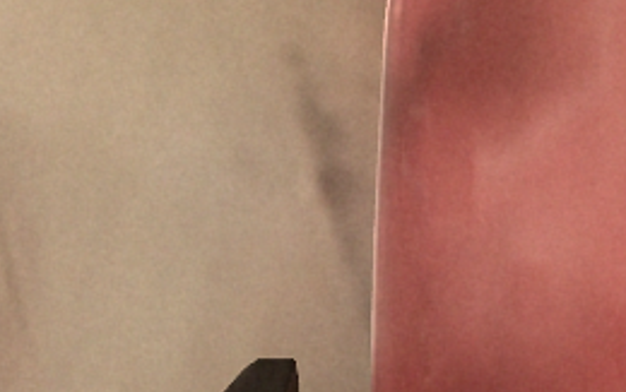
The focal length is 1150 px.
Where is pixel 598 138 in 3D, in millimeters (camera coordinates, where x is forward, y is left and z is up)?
(55, -14, 3)

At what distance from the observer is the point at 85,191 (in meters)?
0.159

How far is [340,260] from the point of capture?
15.6cm

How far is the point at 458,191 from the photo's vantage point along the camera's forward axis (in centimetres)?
6.0

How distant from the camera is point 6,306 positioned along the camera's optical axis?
16.4 cm

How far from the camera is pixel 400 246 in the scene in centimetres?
6.5

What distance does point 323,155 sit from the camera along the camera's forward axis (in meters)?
0.153

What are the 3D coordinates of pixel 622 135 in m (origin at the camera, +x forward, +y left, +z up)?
(0.055, -0.015, 0.003)

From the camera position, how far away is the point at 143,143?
0.156 meters

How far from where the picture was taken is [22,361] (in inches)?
6.52

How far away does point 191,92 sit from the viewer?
0.153m

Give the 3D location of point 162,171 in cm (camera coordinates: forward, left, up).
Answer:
(15.6, 2.0, 0.3)
